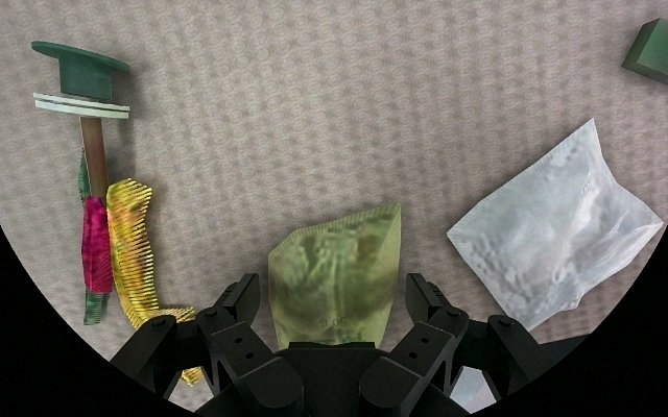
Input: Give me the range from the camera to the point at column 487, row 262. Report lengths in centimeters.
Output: Depth: 16.3 centimeters.
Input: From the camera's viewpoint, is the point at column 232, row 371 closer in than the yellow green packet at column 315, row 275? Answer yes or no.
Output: yes
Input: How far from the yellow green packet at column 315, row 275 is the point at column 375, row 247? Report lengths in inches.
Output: Somewhere around 1.4 inches.
